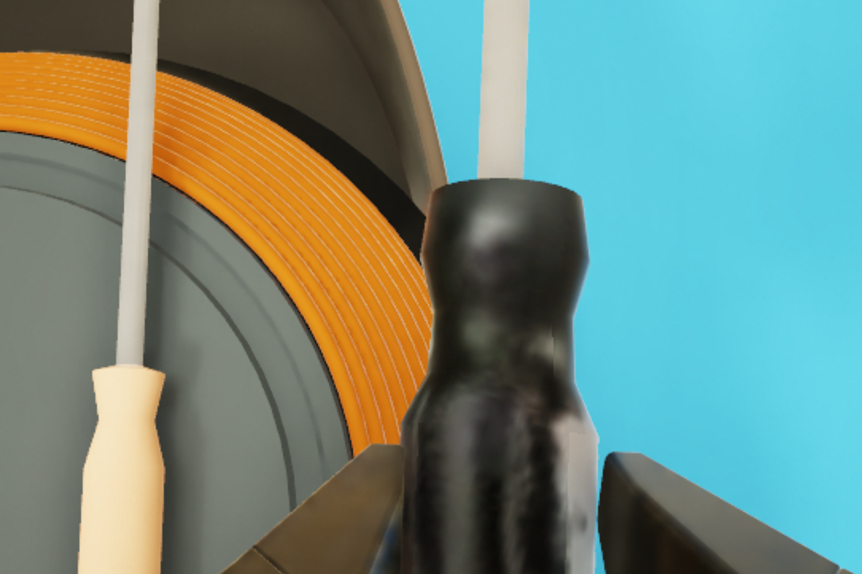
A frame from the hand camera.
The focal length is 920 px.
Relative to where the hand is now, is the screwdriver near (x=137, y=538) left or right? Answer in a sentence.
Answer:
Aligning the TCP with the screwdriver near (x=137, y=538) requires a shift to the left.
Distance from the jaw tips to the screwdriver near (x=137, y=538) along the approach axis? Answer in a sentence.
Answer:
Ignoring sideways offset, the screwdriver near (x=137, y=538) is ahead of the fingertips along the approach axis by 2.5 cm.
